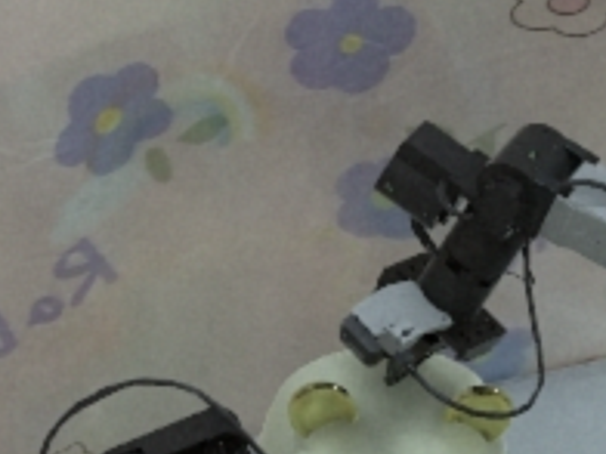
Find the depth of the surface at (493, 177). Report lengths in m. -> The surface at (493, 177) is at a depth of 2.29 metres.
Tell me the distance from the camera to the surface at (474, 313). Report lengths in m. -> Seen from the camera, the surface at (474, 313) lies at a depth of 2.39 metres.
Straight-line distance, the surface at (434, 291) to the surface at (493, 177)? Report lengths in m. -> The segment joining the surface at (434, 291) and the surface at (493, 177) has a length of 0.14 metres.
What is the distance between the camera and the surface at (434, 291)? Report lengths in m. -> From where the picture was taken, the surface at (434, 291) is about 2.38 metres away.
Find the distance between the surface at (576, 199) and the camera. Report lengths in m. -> The camera depth at the surface at (576, 199) is 2.27 metres.
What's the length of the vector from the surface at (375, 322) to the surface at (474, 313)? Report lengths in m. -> The estimated distance from the surface at (474, 313) to the surface at (375, 322) is 0.09 metres.
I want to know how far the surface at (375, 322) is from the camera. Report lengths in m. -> Measured from the camera, the surface at (375, 322) is 2.35 metres away.
